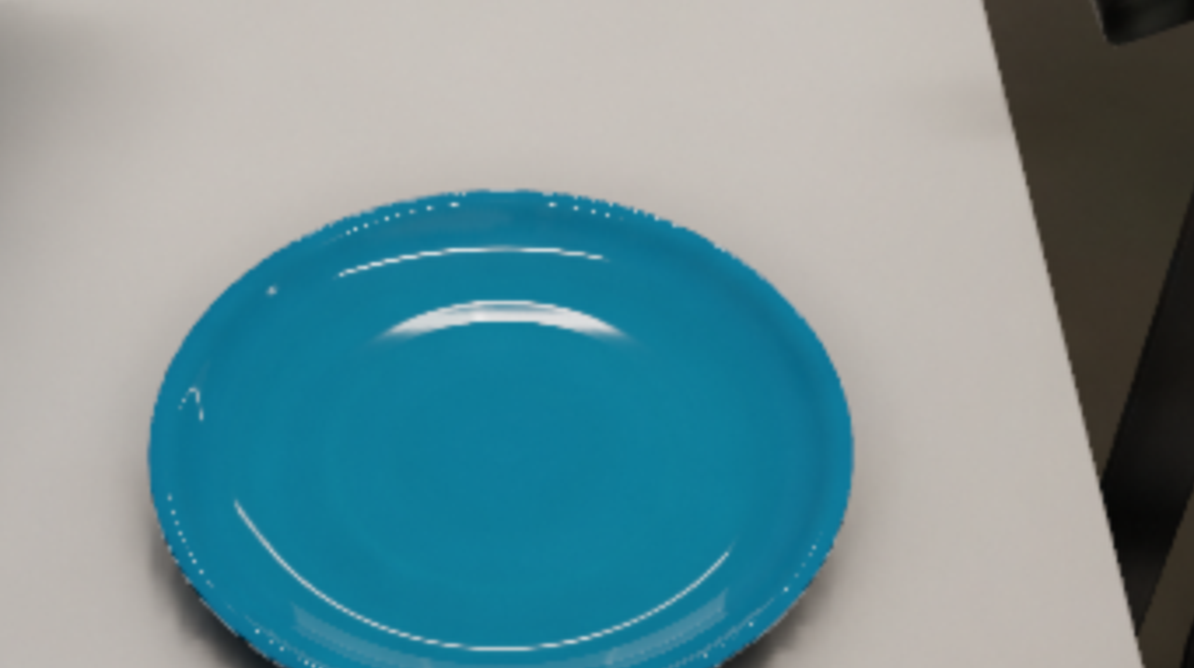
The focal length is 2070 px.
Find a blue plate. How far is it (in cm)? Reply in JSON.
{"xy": [393, 519], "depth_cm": 29.0}
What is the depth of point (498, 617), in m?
0.279
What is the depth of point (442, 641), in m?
0.276
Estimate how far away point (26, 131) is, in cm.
35.1
